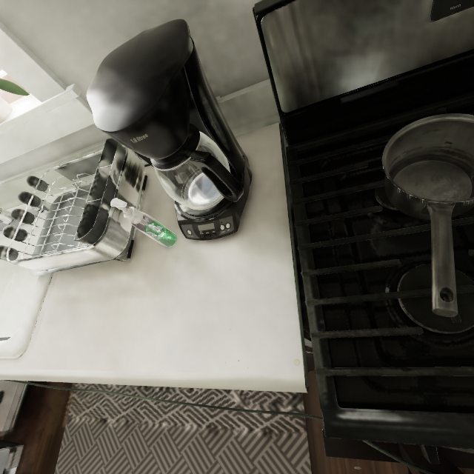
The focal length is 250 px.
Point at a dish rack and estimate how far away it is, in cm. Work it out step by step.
Location: (105, 173)
Endpoints: (90, 188), (113, 196)
Apparent span = √((113 − 90)² + (196 − 188)²) = 24 px
Actual span ≈ 6.1 cm
Distance from the camera = focal length × actual span ÷ apparent span = 250 × 6.1 ÷ 24 = 63.5 cm
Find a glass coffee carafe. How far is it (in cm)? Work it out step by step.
Location: (204, 179)
Endpoints: (173, 199), (227, 159)
Apparent span = √((227 − 173)² + (199 − 159)²) = 67 px
Actual span ≈ 13.9 cm
Distance from the camera = focal length × actual span ÷ apparent span = 250 × 13.9 ÷ 67 = 51.9 cm
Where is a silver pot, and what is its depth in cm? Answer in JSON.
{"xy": [433, 163], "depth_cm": 43.2}
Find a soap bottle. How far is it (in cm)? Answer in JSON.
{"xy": [157, 235], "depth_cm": 56.2}
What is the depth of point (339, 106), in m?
0.517
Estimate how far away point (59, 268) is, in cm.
69.1
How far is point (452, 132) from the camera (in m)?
0.391
